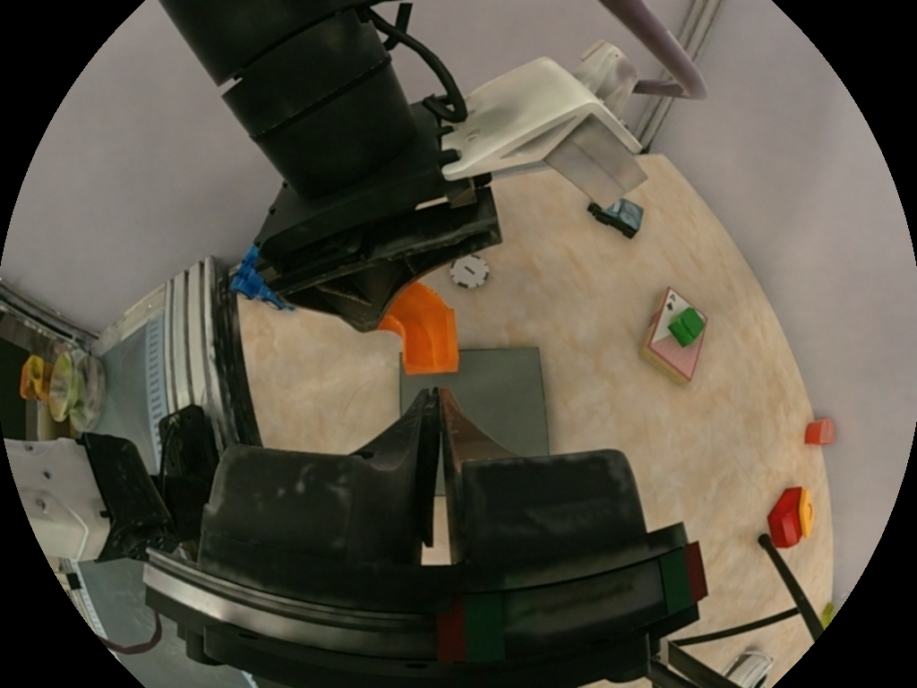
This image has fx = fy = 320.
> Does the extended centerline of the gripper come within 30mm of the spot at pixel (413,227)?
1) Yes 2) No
2
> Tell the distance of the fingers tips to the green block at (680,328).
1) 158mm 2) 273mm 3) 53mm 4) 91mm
2
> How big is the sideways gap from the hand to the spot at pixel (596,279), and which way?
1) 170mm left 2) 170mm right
2
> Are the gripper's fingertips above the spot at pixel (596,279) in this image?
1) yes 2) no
2
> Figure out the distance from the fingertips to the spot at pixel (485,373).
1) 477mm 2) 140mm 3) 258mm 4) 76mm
2
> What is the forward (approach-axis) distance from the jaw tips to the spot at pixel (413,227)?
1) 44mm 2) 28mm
2
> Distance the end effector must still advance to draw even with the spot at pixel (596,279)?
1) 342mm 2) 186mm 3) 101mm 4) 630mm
2
